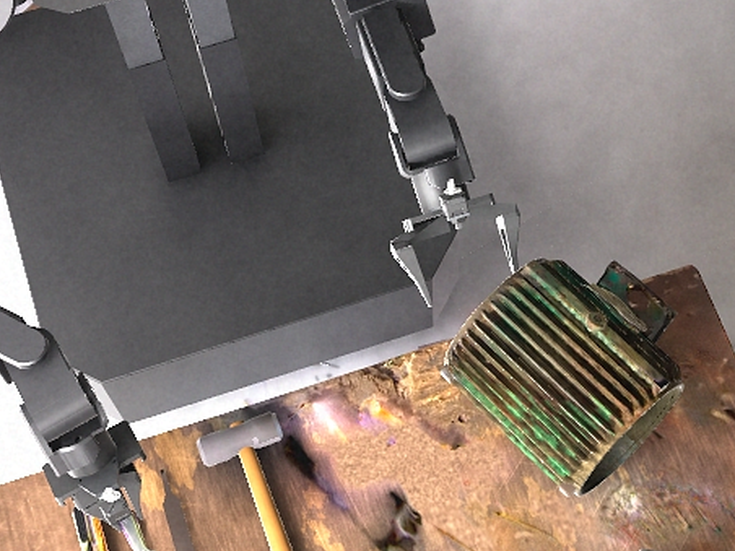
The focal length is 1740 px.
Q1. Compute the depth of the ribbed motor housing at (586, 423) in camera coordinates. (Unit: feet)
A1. 6.0 feet.

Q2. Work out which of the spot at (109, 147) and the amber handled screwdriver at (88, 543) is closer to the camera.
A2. The amber handled screwdriver at (88, 543).

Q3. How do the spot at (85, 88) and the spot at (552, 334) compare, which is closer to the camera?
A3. The spot at (552, 334).

